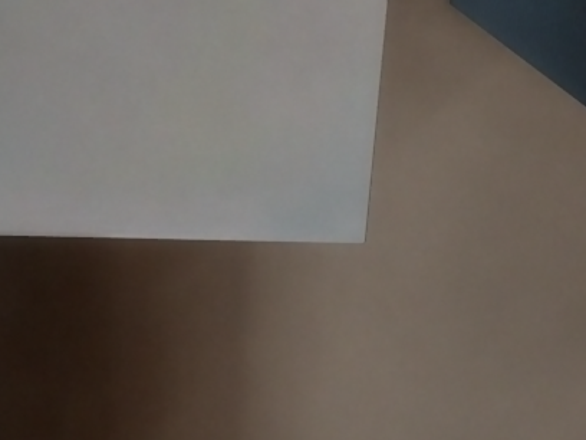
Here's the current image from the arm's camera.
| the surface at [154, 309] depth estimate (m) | 1.24 |
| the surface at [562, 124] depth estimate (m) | 1.17 |
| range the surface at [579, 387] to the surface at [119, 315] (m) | 0.69 |
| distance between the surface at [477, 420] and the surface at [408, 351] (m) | 0.17 |
